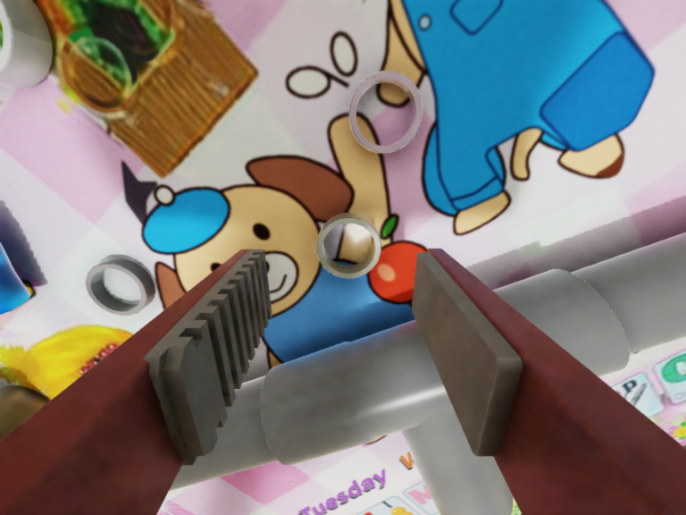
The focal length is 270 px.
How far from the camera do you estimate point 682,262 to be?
8.5cm

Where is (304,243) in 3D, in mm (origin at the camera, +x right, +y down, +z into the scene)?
(-16, -6, 110)

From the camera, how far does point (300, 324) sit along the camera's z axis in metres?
0.123

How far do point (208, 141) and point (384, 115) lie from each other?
0.063 metres

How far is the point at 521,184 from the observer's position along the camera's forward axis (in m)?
0.101

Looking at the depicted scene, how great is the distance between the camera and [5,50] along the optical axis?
77 millimetres

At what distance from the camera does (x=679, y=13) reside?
8.3cm

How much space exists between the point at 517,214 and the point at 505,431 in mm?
91

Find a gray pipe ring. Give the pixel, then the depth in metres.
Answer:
(343, 274), 0.105 metres

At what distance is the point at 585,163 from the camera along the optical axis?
0.324ft

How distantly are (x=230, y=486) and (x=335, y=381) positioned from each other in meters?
0.134

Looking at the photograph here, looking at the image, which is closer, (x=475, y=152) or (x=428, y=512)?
(x=475, y=152)

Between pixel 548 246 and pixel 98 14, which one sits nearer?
pixel 98 14

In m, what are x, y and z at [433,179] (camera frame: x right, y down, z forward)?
(0.034, -0.029, 0.101)

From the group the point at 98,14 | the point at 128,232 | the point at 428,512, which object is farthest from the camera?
the point at 428,512

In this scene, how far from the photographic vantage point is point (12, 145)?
9.7 cm

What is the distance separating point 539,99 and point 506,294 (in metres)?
0.067

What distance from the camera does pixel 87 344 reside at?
128 millimetres
